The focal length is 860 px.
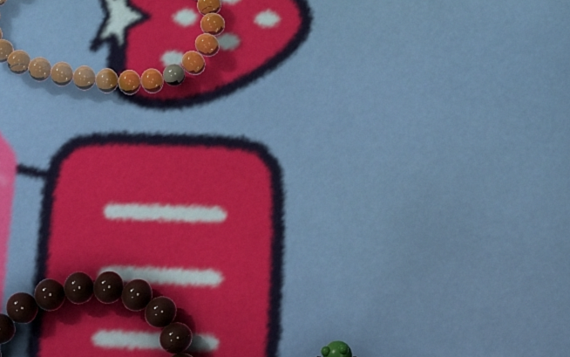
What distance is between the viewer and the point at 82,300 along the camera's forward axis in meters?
0.267

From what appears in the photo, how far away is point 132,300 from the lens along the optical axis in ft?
0.865

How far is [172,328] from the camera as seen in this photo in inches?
10.29

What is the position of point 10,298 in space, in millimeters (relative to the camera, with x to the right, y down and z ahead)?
(-86, 37, 267)

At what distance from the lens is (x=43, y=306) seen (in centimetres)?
26.7

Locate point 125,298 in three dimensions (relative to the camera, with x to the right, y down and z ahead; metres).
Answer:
(-0.049, 0.037, 0.264)

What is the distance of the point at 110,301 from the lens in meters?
0.267

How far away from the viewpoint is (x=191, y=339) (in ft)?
0.867

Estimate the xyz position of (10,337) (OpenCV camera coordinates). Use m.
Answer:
(-0.086, 0.050, 0.267)

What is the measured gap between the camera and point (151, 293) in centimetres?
26.8

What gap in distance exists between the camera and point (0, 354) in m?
0.268

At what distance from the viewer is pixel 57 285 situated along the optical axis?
26.8 centimetres
